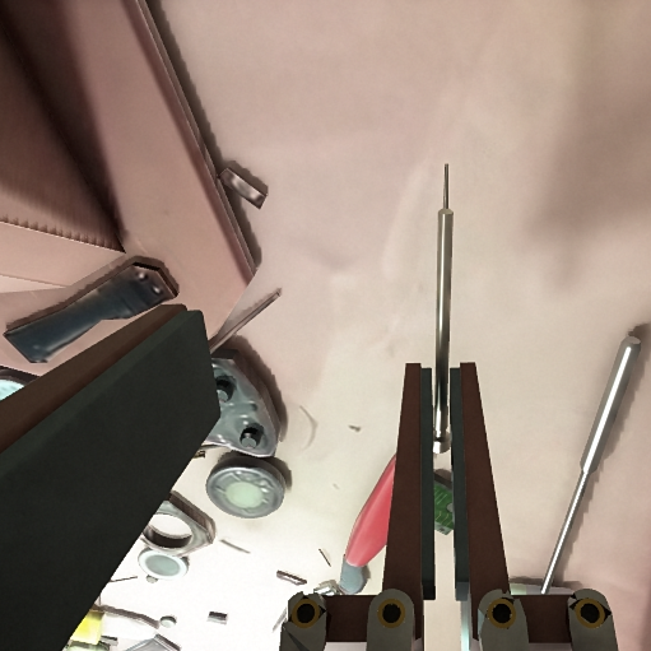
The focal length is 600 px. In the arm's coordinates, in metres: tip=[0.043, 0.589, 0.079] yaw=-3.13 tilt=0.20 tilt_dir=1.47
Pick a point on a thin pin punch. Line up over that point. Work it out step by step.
Thin pin punch: pixel (438, 440)
Where the gripper would land: (440, 231)
Offset right in the image ≈ -0.002 m
Offset up in the image ≈ -0.067 m
Image right, in the arm's axes = (cos(yaw), sin(yaw)) = (cos(-3.13), sin(-3.13)) = (-1.000, -0.012)
Image up, in the arm's axes = (-sin(yaw), cos(yaw)) = (0.012, -1.000)
Move = offset right * image right + offset up * image up = -0.002 * (-1.000, -0.012) + (-0.067) * (0.012, -1.000) = (0.001, 0.067) m
Target = tip + move = (0.043, 0.589) + (0.001, 0.067) = (0.044, 0.656) m
Distance to move = sqrt(0.001^2 + 0.067^2) = 0.067 m
Lined up already (within 0.02 m)? 0.067 >= 0.02, so no
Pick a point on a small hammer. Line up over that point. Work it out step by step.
Small hammer: pixel (609, 407)
Where the gripper would land: (440, 231)
Offset right in the image ≈ 0.062 m
Offset up in the image ≈ -0.084 m
Image right, in the arm's axes = (cos(yaw), sin(yaw)) = (cos(-3.13), sin(-3.13)) = (-1.000, -0.012)
Image up, in the arm's axes = (-sin(yaw), cos(yaw)) = (0.012, -1.000)
Move = offset right * image right + offset up * image up = 0.062 * (-1.000, -0.012) + (-0.084) * (0.012, -1.000) = (-0.063, 0.083) m
Target = tip + move = (0.043, 0.589) + (-0.063, 0.083) = (-0.020, 0.672) m
Distance to move = sqrt((-0.063)^2 + 0.083^2) = 0.104 m
Lined up already (within 0.02 m)? 0.104 >= 0.02, so no
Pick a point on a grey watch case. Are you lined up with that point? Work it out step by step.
Grey watch case: pixel (259, 486)
Where the gripper would land: (440, 231)
Offset right in the image ≈ -0.078 m
Offset up in the image ≈ -0.121 m
Image right, in the arm's axes = (cos(yaw), sin(yaw)) = (cos(-3.13), sin(-3.13)) = (-1.000, -0.012)
Image up, in the arm's axes = (-sin(yaw), cos(yaw)) = (0.012, -1.000)
Move = offset right * image right + offset up * image up = -0.078 * (-1.000, -0.012) + (-0.121) * (0.012, -1.000) = (0.077, 0.122) m
Target = tip + move = (0.043, 0.589) + (0.077, 0.122) = (0.120, 0.711) m
Distance to move = sqrt(0.077^2 + 0.122^2) = 0.144 m
Lined up (within 0.02 m)? 0.144 >= 0.02, so no
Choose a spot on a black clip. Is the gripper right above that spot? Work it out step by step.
Black clip: pixel (40, 338)
Where the gripper would land: (440, 231)
Offset right in the image ≈ -0.142 m
Offset up in the image ≈ -0.045 m
Image right, in the arm's axes = (cos(yaw), sin(yaw)) = (cos(-3.13), sin(-3.13)) = (-1.000, -0.012)
Image up, in the arm's axes = (-sin(yaw), cos(yaw)) = (0.012, -1.000)
Move = offset right * image right + offset up * image up = -0.142 * (-1.000, -0.012) + (-0.045) * (0.012, -1.000) = (0.141, 0.047) m
Target = tip + move = (0.043, 0.589) + (0.141, 0.047) = (0.184, 0.636) m
Distance to move = sqrt(0.141^2 + 0.047^2) = 0.149 m
Lined up (within 0.02 m)? 0.149 >= 0.02, so no
